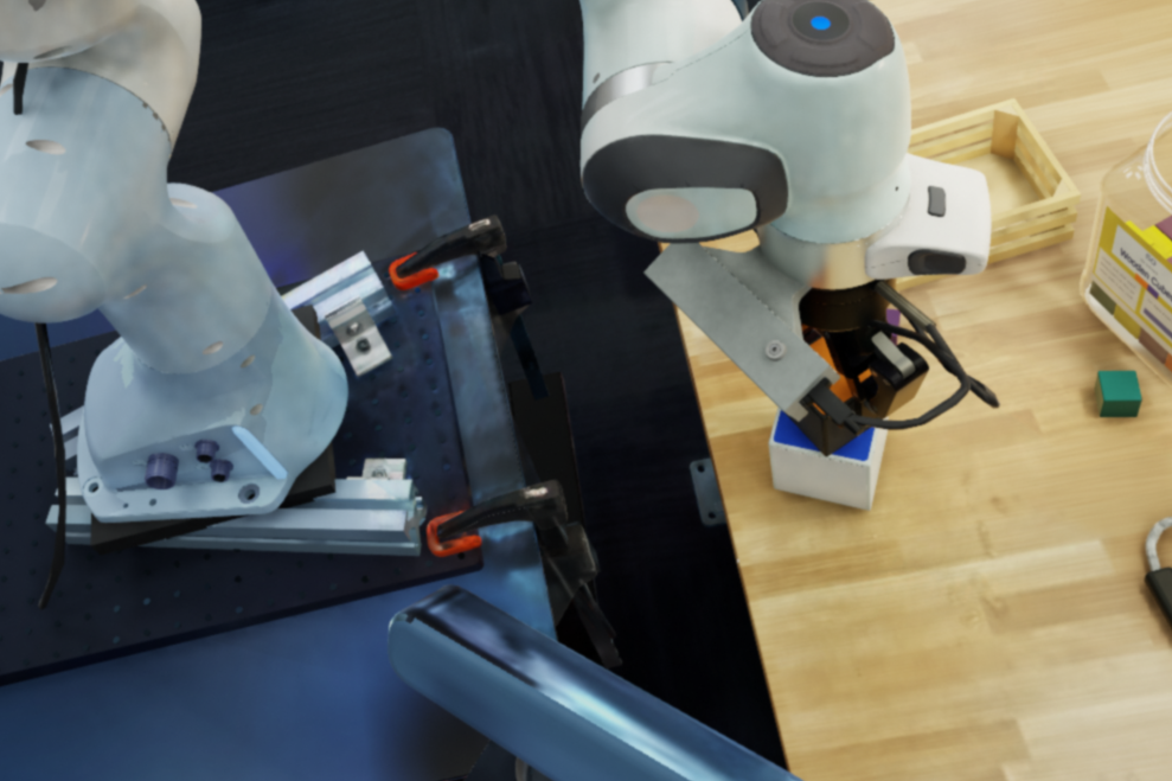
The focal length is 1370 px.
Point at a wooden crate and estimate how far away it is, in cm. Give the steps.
Pixel: (1012, 167)
Endpoints: (954, 116), (1045, 246)
Apparent size = sqrt((1045 - 954)**2 + (246 - 116)**2) = 159 px
Real size ~ 12.6 cm
Distance from the camera = focal length * real size / apparent size = 1370 * 12.6 / 159 = 108.6 cm
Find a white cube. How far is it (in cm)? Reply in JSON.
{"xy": [794, 456], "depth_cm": 97.8}
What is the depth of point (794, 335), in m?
0.782
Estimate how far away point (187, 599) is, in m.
1.054
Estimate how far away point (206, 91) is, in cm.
256.5
